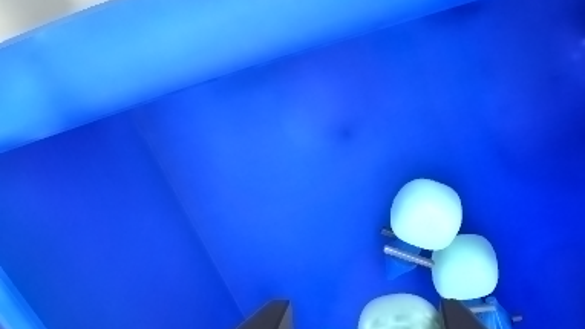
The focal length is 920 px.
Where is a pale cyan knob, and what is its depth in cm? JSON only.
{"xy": [435, 207], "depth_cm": 16.4}
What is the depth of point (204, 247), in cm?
17.9
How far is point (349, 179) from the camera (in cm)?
17.1
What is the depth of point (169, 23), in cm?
9.9
